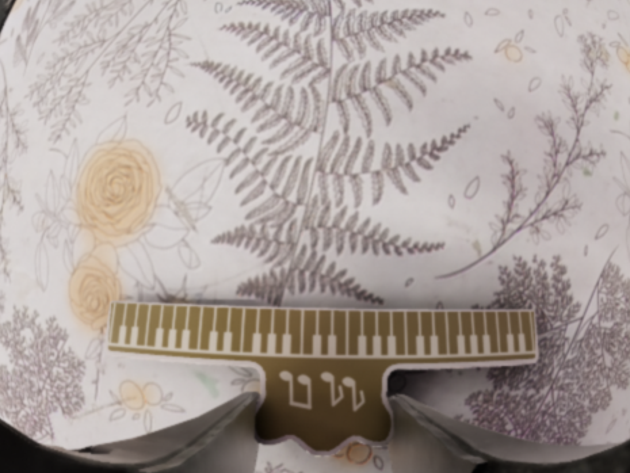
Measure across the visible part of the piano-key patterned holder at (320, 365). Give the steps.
Real span ≈ 4.6 cm
Endpoints: (319, 456), (322, 307)
Span in pixels = √((322 - 319)² + (456 - 307)²) = 149 px
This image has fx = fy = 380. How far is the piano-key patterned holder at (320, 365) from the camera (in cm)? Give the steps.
Depth = focal length × real span / span in pixels = 380 × 4.6 / 149 = 11.7 cm
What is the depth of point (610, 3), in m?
0.109
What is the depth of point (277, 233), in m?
0.128
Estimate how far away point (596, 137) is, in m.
0.118
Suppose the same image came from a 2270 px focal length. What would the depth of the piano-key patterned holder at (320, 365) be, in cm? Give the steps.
Depth = focal length × real span / span in pixels = 2270 × 4.6 / 149 = 70.1 cm
